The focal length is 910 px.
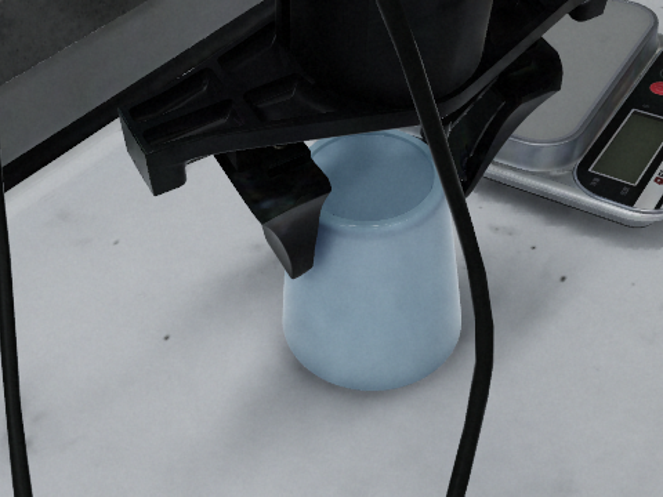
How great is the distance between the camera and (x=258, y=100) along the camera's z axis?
25.6 cm

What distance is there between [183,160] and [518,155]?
0.683 ft

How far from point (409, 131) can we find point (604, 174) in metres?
0.093

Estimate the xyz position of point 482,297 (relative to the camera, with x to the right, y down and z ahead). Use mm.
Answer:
(30, 10, 179)

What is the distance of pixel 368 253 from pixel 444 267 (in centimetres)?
3.7

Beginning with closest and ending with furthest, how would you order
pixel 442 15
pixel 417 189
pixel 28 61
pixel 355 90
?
pixel 442 15, pixel 355 90, pixel 417 189, pixel 28 61

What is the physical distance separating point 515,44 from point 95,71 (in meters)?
0.302

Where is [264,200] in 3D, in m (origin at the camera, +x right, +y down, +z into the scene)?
(-0.019, -0.014, 0.261)

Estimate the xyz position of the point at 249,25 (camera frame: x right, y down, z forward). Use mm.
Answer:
(-54, -148, 606)

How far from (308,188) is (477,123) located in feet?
0.247

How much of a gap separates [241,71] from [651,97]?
0.858ft

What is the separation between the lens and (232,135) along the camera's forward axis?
0.802ft

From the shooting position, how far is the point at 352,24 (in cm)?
23.2

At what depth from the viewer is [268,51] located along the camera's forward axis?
0.883ft

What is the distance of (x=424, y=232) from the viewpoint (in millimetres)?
317

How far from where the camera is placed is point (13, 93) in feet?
1.538

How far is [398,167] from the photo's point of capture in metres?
0.329

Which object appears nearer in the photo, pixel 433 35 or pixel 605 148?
pixel 433 35

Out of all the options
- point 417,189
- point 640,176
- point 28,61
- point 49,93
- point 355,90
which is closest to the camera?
point 355,90

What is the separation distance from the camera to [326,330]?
0.344 m

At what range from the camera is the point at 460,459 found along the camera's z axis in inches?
7.39

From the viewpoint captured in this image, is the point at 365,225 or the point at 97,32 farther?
the point at 97,32

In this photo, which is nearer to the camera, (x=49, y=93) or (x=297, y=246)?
(x=297, y=246)
